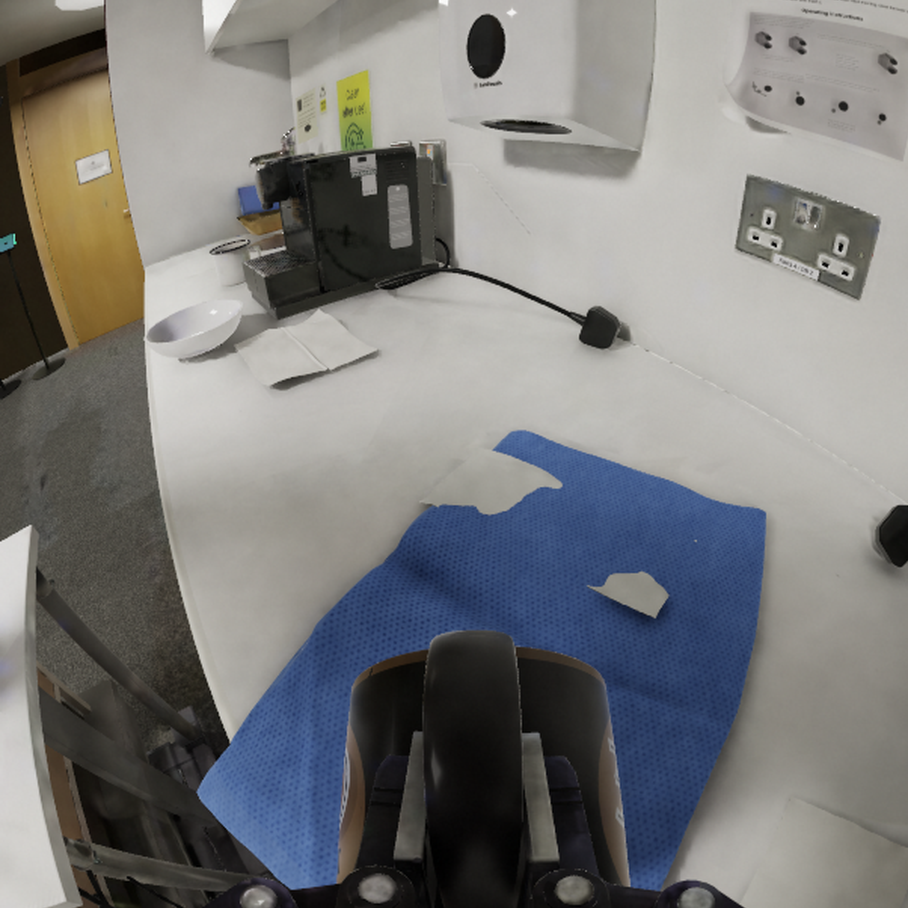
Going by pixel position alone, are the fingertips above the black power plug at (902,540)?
no

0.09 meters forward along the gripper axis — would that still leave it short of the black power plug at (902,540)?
yes

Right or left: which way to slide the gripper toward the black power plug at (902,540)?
right

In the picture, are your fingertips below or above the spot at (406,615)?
below

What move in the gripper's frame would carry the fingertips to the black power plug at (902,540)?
0.347 meters right, 0.031 meters down, 0.189 meters forward

